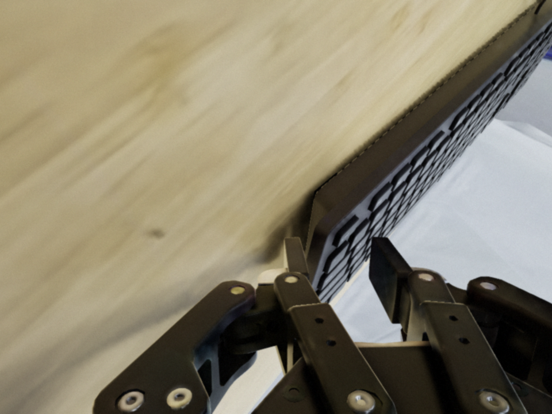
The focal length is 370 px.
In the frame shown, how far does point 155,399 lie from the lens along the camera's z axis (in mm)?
77

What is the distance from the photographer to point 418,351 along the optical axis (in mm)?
94

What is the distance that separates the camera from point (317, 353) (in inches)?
3.30

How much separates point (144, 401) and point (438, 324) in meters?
0.072

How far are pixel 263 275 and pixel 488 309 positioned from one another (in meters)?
0.076

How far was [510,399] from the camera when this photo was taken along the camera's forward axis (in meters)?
0.071

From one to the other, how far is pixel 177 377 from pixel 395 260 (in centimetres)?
9.3

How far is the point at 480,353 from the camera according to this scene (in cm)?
8.4

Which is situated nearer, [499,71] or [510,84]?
[499,71]

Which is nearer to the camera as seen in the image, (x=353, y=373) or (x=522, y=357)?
(x=353, y=373)

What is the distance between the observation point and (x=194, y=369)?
0.085 m

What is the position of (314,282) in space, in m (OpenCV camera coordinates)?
(0.020, 0.039, 0.187)

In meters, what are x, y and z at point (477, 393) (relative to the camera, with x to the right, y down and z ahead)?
(0.040, 0.037, 0.073)

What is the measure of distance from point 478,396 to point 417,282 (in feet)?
0.171

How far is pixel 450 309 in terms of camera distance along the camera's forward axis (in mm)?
100

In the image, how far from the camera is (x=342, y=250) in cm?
17.7

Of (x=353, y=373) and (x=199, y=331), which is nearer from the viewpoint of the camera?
(x=353, y=373)
